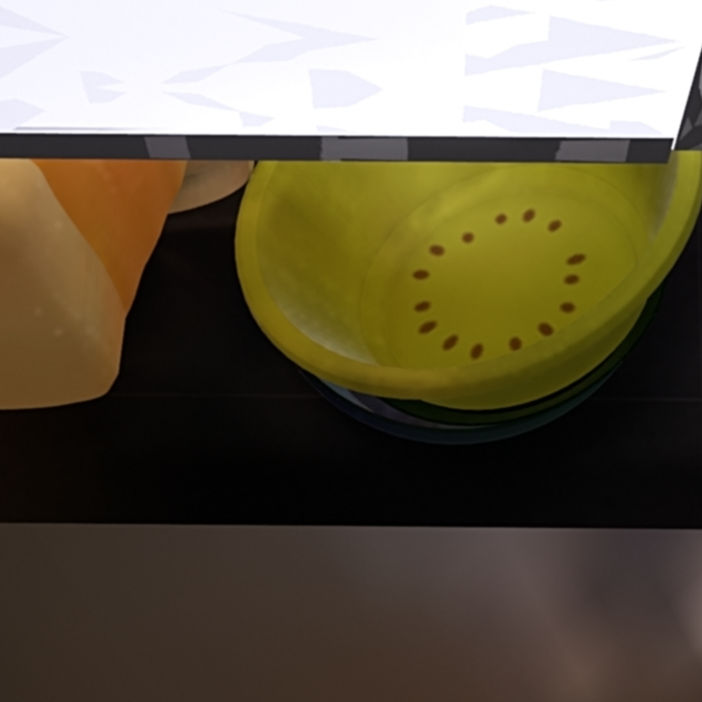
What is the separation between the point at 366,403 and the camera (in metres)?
2.03

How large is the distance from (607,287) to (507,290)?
8.0 centimetres

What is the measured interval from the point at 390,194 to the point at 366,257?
2.10 inches

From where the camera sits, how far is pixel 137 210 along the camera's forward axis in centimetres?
173.6

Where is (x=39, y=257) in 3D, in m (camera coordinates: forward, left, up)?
(1.492, 0.185, 0.055)

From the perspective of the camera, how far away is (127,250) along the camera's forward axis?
1.76 m

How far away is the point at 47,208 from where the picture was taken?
4.888ft

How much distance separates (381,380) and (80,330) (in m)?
0.22

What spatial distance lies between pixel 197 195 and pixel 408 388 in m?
0.34

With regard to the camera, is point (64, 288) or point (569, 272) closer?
point (64, 288)

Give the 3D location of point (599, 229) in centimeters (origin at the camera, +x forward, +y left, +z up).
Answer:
(193.3, -19.2, 9.4)

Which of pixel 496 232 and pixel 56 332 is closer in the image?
pixel 56 332

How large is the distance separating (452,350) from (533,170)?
0.17 metres

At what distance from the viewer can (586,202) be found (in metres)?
1.95

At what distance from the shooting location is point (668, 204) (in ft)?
5.95

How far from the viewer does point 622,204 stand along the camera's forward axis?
192.6 cm

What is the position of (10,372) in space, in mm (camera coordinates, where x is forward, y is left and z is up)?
(1771, 240, -15)

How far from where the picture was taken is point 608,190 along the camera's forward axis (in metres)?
1.94

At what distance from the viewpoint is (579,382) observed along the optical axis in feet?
6.13

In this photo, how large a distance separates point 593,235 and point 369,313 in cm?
18.4
